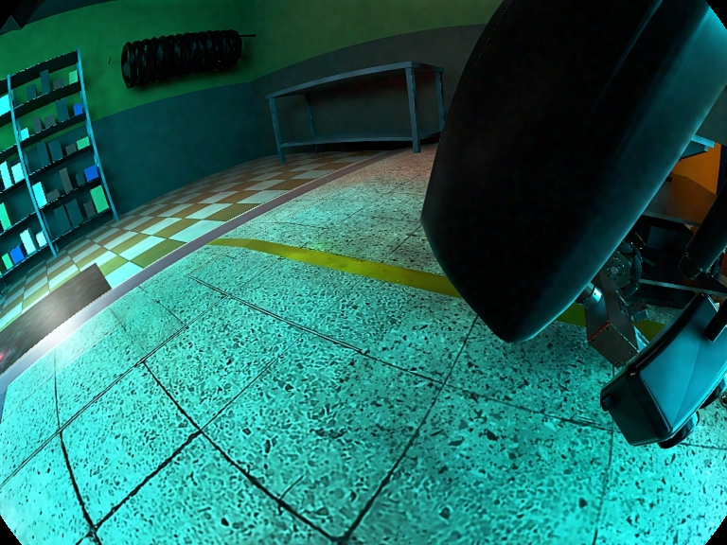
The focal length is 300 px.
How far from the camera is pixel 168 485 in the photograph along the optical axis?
32.1 cm

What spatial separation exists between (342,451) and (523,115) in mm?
442

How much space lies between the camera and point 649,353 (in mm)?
104

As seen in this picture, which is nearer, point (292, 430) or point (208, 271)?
point (292, 430)

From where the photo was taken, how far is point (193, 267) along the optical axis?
1002mm

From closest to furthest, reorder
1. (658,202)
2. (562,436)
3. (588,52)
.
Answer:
(588,52), (562,436), (658,202)

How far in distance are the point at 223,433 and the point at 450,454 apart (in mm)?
359

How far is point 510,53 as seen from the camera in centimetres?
9.0

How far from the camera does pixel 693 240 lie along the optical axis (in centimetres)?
17.5

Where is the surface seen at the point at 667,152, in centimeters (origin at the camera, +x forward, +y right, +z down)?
(6.3, 11.1, -4.4)

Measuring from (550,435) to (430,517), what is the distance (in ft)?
0.697

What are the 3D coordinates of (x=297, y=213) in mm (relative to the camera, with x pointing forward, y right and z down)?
(1311, -295, -265)

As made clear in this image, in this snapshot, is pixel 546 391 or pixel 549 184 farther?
pixel 546 391

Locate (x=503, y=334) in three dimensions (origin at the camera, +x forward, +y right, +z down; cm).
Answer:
(13.3, 6.8, 3.0)

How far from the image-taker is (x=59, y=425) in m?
0.378

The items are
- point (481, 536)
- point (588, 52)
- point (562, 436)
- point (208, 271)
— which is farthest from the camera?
point (208, 271)

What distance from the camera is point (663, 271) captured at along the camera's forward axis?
16.12 inches

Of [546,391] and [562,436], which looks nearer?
[562,436]

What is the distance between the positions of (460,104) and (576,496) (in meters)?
0.463

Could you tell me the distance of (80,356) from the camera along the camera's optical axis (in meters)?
0.589

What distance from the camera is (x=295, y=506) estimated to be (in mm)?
311

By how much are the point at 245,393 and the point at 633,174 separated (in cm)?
58.0

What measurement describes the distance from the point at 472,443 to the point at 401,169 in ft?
5.547
